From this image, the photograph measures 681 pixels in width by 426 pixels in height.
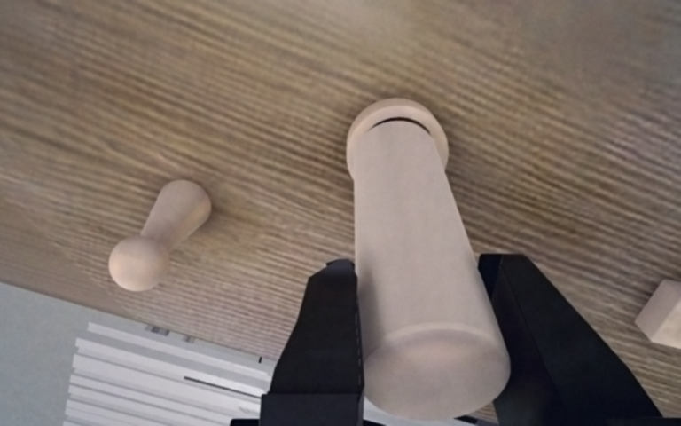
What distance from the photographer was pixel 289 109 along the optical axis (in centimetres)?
18.8

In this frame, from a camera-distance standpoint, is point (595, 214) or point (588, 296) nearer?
point (595, 214)

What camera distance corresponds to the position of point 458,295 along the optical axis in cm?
8.5

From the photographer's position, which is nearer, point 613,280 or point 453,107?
point 453,107

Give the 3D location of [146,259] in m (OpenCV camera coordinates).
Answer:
(-0.066, 0.016, 0.155)

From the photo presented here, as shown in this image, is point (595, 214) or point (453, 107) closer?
point (453, 107)

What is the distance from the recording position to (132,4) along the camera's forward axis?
17.2cm

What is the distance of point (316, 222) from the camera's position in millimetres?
211

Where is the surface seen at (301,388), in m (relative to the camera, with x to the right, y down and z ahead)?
(-0.006, 0.026, 0.067)

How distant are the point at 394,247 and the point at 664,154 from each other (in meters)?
0.163

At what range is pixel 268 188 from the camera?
20.4cm

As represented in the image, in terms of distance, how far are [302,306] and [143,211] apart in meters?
0.154

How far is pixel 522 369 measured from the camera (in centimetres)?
8.1

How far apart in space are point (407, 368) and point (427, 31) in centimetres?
13.6

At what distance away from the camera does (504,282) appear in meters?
0.090

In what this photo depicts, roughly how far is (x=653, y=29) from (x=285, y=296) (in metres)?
0.194

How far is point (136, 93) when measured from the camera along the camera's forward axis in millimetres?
186

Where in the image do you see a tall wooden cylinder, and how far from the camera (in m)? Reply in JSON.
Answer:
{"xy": [432, 344], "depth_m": 0.080}
